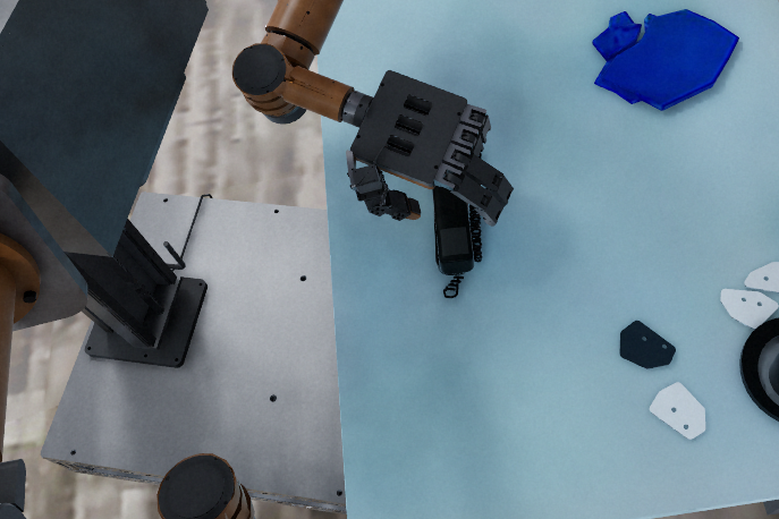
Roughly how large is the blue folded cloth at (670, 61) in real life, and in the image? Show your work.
Real size ≈ 19.8 cm
Edge pixels: (606, 29), (714, 83)
Apparent size = √((714 − 606)² + (83 − 29)²) = 121 px
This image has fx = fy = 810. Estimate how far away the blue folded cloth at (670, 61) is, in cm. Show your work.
Depth = focal length × real size / apparent size = 810 × 19.8 / 121 = 132.5 cm
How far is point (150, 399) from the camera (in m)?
1.45
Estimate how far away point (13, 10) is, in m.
0.63
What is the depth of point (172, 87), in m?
0.91
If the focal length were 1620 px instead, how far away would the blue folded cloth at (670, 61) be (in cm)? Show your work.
Depth = focal length × real size / apparent size = 1620 × 19.8 / 121 = 265.1 cm
